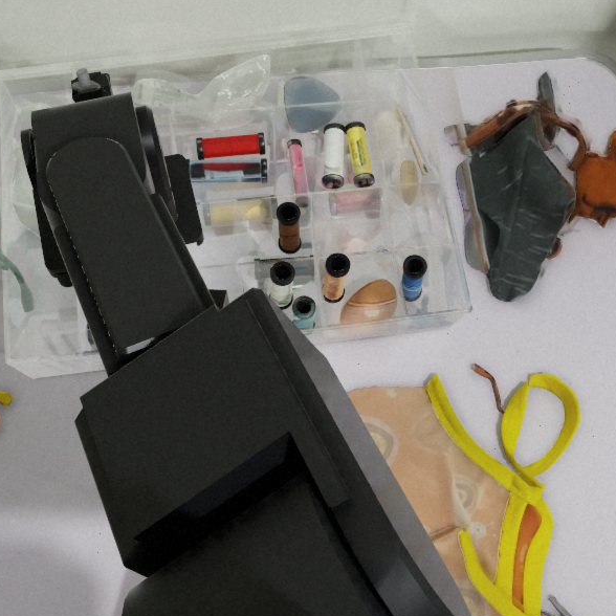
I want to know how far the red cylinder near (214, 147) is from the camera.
I'd say 32.7 inches.
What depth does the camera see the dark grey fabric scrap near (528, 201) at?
Estimated at 32.2 inches.
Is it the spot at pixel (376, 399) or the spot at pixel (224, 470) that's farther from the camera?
The spot at pixel (376, 399), I'd say.
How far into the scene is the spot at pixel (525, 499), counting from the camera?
I'd estimate 29.1 inches.
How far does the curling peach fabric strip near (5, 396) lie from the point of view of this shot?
30.2 inches from the camera.
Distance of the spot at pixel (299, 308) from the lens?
About 30.2 inches from the camera.
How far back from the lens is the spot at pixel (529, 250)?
It's roughly 31.9 inches from the lens.
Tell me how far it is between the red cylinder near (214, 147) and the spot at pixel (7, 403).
That's roughly 10.1 inches.
